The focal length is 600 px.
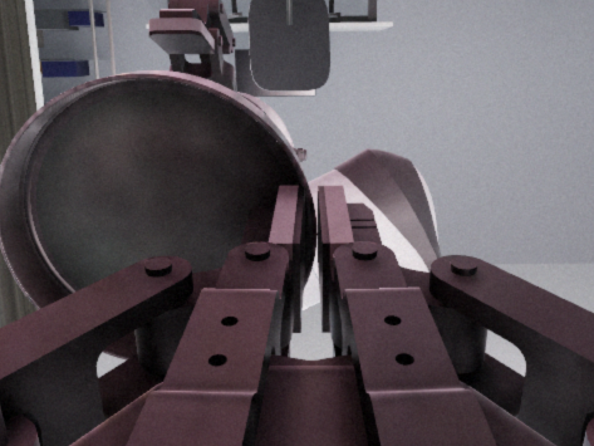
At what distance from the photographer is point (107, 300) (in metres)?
0.10

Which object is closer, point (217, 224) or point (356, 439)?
point (356, 439)

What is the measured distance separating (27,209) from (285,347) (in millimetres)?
87

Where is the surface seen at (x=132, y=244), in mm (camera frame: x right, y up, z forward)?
(-46, -6, 167)

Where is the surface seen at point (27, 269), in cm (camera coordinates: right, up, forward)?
(-7.3, -1.2, 16.4)

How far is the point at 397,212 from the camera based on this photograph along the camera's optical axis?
0.46 metres

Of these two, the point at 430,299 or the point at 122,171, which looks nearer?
the point at 430,299

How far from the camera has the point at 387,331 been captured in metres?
0.09

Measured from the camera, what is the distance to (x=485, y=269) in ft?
0.36

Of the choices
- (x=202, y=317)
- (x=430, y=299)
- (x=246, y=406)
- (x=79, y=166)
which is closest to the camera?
(x=246, y=406)

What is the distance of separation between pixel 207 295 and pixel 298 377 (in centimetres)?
2.0

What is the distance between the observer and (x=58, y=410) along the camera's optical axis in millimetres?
95

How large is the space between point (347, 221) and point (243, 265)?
0.03m

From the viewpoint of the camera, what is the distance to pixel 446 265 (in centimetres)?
11.2

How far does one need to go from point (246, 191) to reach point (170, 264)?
52mm

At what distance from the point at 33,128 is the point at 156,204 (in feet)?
0.12

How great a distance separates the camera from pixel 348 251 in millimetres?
118

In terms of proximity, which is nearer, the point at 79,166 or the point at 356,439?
the point at 356,439

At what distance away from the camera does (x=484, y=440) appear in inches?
2.48

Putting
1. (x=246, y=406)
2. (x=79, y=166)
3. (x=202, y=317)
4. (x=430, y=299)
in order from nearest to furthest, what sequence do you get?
(x=246, y=406) < (x=202, y=317) < (x=430, y=299) < (x=79, y=166)

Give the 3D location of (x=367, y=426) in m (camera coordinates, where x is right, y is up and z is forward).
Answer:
(0.009, -0.024, 0.073)

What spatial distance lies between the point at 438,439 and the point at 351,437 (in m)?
0.01

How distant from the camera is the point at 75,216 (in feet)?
0.54
